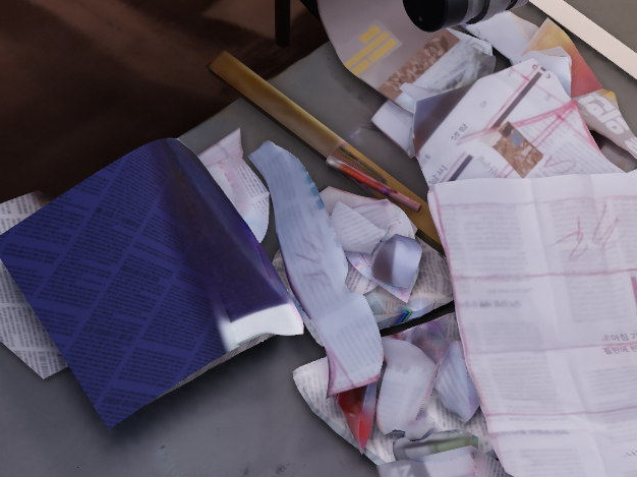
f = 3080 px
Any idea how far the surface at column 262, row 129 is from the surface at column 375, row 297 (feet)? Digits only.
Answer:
0.7
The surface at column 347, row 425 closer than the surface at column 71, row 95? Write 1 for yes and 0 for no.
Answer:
1
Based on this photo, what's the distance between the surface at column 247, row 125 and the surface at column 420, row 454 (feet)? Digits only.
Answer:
1.3
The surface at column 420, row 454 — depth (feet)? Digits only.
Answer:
9.1
